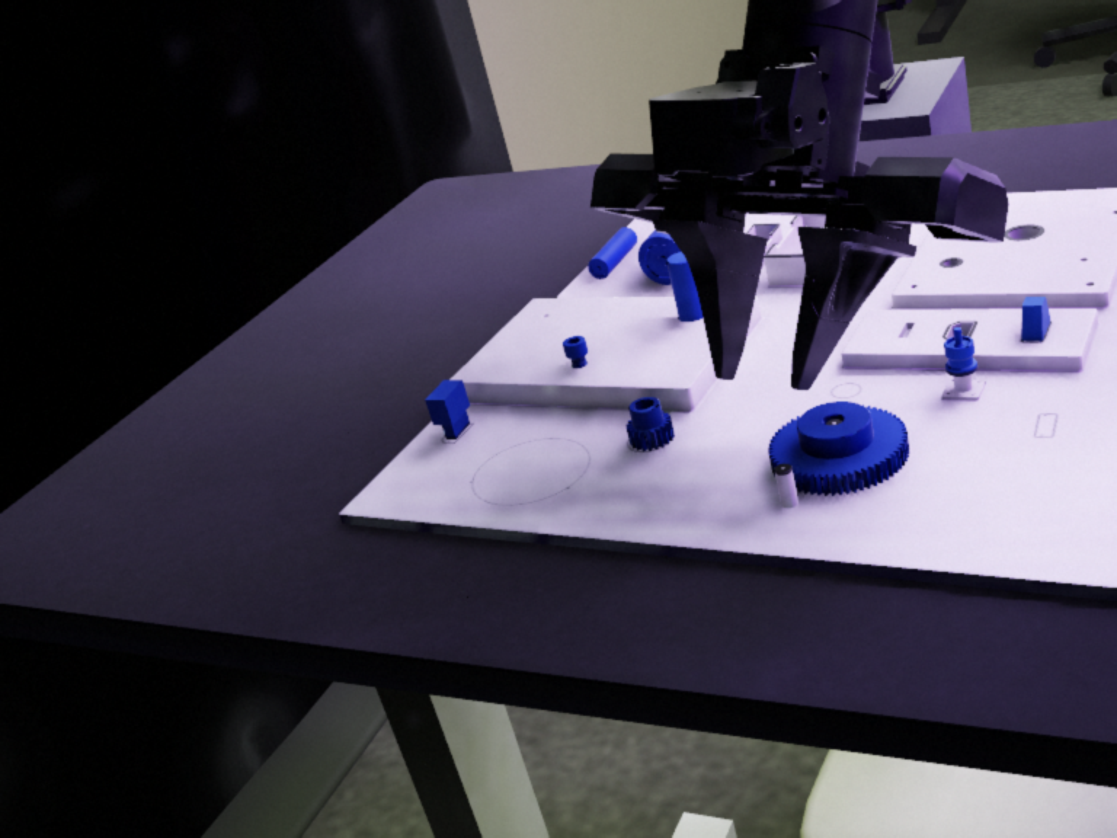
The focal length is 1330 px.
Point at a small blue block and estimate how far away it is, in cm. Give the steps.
Position in the image: (1034, 314)
Edge pixels: (1035, 296), (1035, 341)
Size in pixels = 341 - 296 = 45 px
Actual size ~ 2.2 cm
Distance from the camera = focal length * actual size / size in pixels = 1330 * 2.2 / 45 = 65.0 cm
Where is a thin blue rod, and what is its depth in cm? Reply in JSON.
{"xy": [629, 237], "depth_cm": 88.4}
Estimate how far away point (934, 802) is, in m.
1.17
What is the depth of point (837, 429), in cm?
59.3
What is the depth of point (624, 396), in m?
0.70
